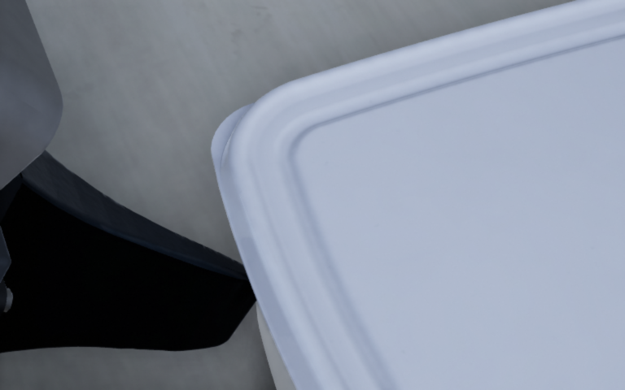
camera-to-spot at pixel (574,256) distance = 276 mm
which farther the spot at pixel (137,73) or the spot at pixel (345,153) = the spot at pixel (137,73)
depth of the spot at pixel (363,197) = 288 mm
